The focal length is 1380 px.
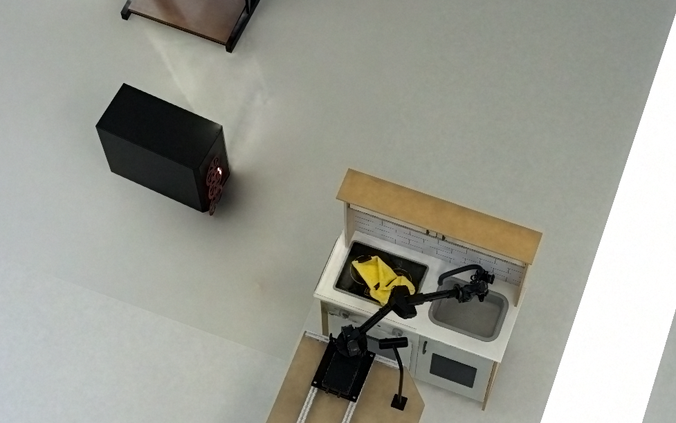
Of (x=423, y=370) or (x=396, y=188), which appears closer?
(x=396, y=188)

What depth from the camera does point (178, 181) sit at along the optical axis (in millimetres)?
5174

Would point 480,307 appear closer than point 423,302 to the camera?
No

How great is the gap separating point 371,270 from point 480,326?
0.414 meters

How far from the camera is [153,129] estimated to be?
5088 mm

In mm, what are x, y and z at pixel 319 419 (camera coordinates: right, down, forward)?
(-60, 671, 4444)

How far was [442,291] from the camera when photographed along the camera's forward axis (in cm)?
429.5

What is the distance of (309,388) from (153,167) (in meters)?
1.174

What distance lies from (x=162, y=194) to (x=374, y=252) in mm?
1083

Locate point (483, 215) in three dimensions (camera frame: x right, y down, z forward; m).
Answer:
(0.451, 0.013, 4.266)

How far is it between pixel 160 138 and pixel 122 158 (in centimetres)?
25.7

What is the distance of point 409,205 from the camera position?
428.3cm

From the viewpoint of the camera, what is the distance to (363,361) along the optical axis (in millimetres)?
4500

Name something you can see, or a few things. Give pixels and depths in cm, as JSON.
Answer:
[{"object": "door", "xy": [466, 381], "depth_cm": 478.2}]

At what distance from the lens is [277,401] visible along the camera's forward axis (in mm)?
4473

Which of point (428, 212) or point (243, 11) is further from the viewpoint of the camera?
point (243, 11)

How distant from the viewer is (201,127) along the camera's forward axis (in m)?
5.091

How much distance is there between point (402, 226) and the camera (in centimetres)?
440.9
